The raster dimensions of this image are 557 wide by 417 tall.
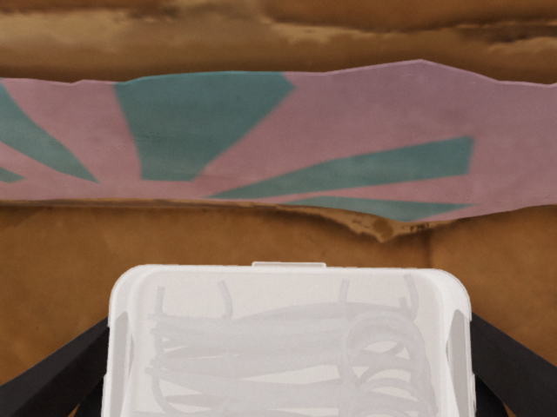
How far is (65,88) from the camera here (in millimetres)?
59

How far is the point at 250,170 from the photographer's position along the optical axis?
9.0 cm

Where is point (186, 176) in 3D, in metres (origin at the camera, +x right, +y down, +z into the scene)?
(-0.019, -0.007, 0.096)

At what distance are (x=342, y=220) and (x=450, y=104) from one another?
0.08 metres

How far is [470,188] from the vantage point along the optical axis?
3.73 inches

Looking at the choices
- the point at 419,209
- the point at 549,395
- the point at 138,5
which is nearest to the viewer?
the point at 138,5

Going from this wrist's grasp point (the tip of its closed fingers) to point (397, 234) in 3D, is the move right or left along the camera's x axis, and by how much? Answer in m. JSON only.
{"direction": "right", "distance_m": 0.032}

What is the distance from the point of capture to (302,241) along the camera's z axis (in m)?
0.13

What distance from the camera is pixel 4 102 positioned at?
64 mm

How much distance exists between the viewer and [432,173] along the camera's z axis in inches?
3.49

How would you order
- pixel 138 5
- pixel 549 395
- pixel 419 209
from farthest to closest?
pixel 419 209, pixel 549 395, pixel 138 5

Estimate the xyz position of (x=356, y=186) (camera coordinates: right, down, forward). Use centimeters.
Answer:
(1.7, -0.5, 9.8)

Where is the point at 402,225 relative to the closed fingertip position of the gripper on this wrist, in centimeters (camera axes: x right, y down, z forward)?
(3.4, -2.5, 2.0)

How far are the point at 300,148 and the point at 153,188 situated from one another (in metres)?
0.04

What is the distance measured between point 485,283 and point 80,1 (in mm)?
123

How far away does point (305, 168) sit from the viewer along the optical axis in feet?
0.30

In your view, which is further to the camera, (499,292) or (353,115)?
(499,292)

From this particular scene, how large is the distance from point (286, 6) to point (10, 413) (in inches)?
2.74

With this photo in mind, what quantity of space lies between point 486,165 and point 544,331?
71 mm

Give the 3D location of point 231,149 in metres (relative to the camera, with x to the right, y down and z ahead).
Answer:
(-0.008, -0.010, 0.080)

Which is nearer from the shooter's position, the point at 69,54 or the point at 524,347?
the point at 69,54

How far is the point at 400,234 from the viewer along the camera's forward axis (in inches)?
5.26

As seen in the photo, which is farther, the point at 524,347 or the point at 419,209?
the point at 419,209

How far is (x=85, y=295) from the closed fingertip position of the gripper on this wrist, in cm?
6.2

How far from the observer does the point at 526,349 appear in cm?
8.6

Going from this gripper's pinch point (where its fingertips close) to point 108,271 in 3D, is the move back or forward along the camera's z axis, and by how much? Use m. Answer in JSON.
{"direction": "forward", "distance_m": 0.020}

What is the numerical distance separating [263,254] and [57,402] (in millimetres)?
67
